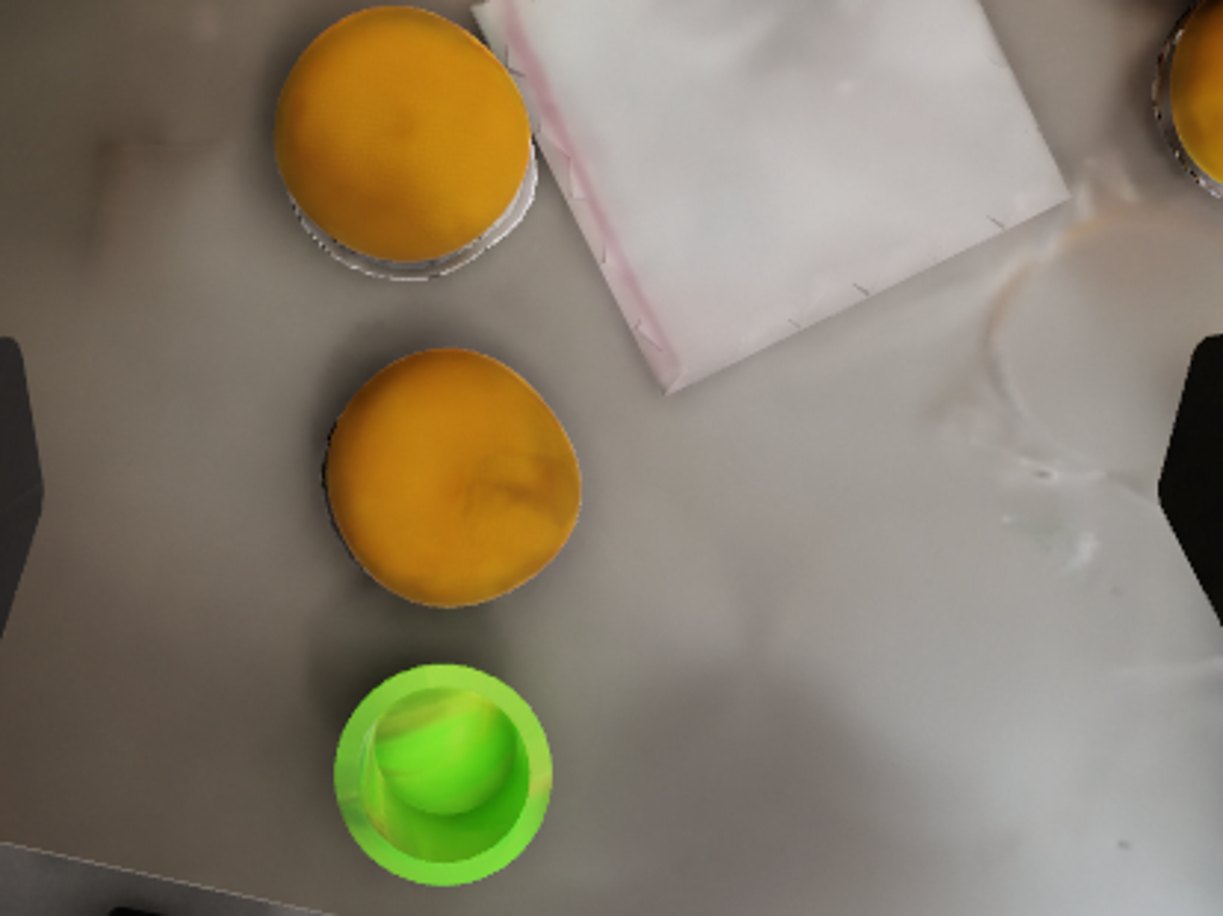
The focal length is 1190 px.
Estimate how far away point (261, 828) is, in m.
0.42
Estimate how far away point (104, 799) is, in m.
0.42
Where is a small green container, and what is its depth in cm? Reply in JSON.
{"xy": [423, 814], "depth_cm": 41.8}
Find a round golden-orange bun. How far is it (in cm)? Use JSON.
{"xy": [471, 521], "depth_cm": 39.3}
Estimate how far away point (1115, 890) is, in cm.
42.3
